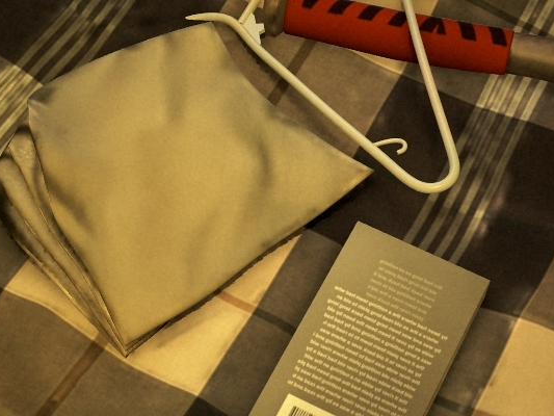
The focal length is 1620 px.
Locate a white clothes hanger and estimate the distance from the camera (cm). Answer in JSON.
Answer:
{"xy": [248, 26], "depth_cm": 122.1}

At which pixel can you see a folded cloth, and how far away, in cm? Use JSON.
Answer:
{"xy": [137, 136], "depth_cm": 113.4}

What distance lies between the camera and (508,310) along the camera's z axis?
1.098m

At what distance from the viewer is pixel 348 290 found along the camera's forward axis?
108.1cm

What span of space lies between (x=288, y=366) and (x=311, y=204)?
0.132 metres

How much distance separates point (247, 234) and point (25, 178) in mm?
158

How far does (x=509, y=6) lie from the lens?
4.004 ft

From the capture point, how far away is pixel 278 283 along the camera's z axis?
1109 millimetres

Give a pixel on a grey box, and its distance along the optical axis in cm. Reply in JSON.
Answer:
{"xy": [387, 305], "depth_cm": 107.7}

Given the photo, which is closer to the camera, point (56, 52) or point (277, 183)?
point (277, 183)

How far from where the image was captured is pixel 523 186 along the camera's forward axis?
1.164m

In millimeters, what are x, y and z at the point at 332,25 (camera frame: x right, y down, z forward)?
(41, -137, 1213)

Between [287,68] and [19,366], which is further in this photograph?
[287,68]

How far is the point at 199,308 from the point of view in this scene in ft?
3.598

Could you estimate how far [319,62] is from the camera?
121.9cm

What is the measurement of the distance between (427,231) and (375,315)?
11.2cm

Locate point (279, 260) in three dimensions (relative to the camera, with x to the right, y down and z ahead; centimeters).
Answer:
(0.1, 3.6, 111.9)

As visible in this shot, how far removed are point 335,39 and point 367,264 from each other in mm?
209

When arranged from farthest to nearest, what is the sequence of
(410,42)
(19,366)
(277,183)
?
1. (410,42)
2. (277,183)
3. (19,366)

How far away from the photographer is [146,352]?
42.41 inches
